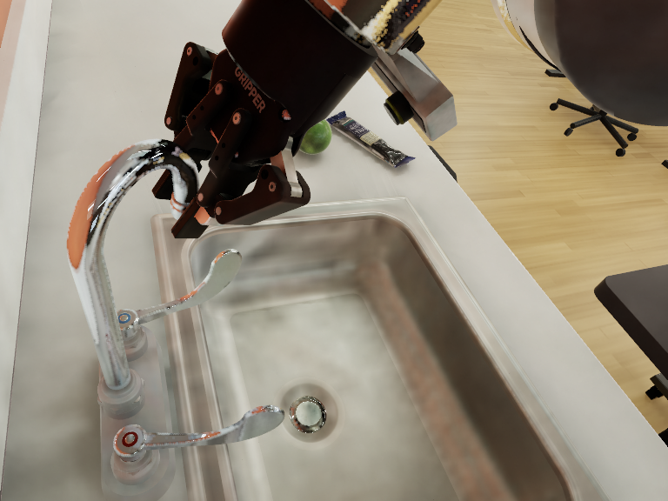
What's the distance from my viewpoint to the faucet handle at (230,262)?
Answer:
~15.1in.
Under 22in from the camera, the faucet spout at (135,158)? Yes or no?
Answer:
Yes.
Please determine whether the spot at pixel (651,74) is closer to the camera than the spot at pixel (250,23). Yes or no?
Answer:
Yes.
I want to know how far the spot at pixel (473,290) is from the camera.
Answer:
~22.3in.
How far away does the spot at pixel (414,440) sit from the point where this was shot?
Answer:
~20.9in.
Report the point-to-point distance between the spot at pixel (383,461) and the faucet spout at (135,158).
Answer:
~17.0in.
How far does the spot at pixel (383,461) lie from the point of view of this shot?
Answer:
~19.9in.
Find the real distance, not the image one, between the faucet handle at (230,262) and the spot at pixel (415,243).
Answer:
~11.9in.
